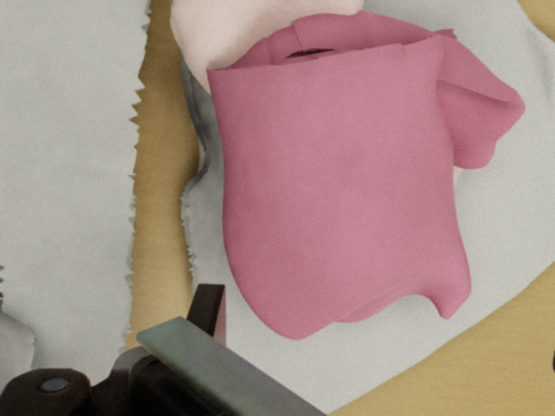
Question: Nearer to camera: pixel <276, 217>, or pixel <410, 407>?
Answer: pixel <276, 217>

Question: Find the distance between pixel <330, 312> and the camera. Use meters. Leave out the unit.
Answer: 0.266

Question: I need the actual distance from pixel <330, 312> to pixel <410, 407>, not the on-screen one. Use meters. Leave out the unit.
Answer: 0.153

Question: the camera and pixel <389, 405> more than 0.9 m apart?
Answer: no

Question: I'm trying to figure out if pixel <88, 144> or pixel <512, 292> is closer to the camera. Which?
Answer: pixel <88, 144>

